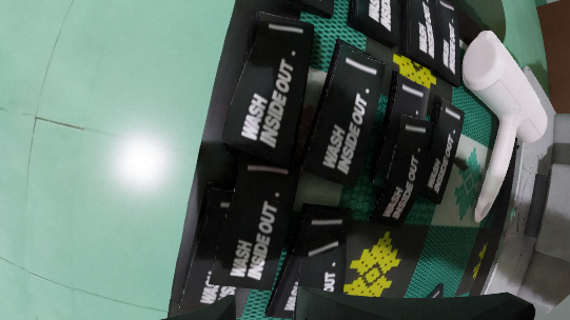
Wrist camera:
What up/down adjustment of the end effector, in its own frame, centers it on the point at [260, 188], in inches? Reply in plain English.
The up/down move of the end effector in its own frame that lines it up with the point at [260, 188] is 1.5 in up.
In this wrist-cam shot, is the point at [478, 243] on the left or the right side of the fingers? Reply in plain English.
Confirmed: right.
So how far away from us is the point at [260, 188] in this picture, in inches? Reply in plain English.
Close to 6.0 in.
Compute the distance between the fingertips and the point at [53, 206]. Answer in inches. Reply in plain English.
My estimate: 17.2 in.
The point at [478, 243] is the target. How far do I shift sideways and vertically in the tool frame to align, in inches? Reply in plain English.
Move the gripper 11.2 in to the right and 2.1 in down.
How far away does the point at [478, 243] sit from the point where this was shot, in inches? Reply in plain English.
Roughly 8.8 in.
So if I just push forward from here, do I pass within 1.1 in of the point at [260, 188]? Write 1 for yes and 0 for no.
0
